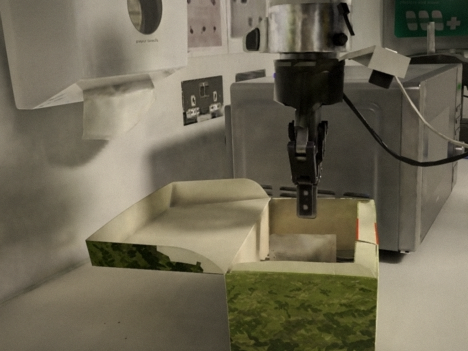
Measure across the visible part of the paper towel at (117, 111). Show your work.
Real size ≈ 7.6 cm
Endpoints: (114, 85), (121, 137)
Size in the image = √((121 - 114)² + (137 - 85)²) = 52 px
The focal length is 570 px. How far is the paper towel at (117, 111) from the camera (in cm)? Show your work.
Depth = focal length × real size / size in the image = 570 × 7.6 / 52 = 83.3 cm
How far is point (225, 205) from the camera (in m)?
0.734
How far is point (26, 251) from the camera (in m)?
0.774
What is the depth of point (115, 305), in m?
0.724
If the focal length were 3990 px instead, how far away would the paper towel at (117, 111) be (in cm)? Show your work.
Depth = focal length × real size / size in the image = 3990 × 7.6 / 52 = 583.2 cm
